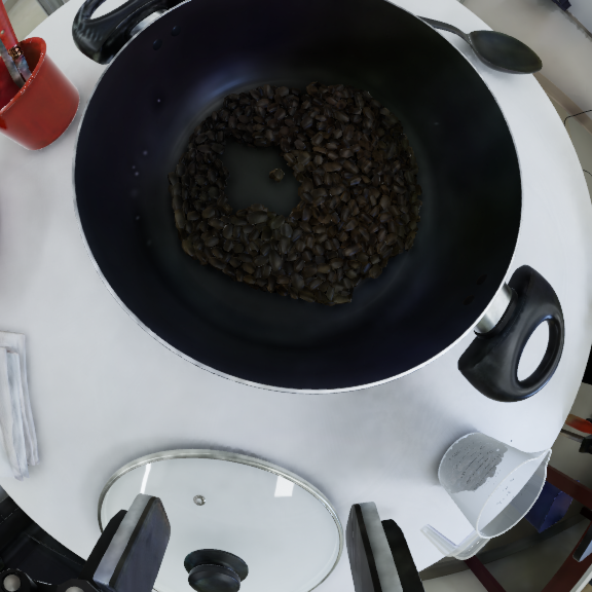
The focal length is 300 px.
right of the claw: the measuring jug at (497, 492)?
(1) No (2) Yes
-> (2)
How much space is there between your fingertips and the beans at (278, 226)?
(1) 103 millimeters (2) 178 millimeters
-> (2)
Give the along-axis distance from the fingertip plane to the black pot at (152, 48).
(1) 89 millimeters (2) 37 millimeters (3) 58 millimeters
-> (1)
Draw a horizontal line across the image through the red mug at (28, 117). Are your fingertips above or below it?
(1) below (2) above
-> (1)
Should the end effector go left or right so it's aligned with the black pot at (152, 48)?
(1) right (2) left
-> (2)
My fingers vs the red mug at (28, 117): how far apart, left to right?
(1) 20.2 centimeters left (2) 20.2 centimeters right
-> (1)
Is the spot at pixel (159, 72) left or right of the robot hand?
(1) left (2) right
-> (1)
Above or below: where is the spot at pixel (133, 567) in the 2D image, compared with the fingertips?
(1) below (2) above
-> (1)
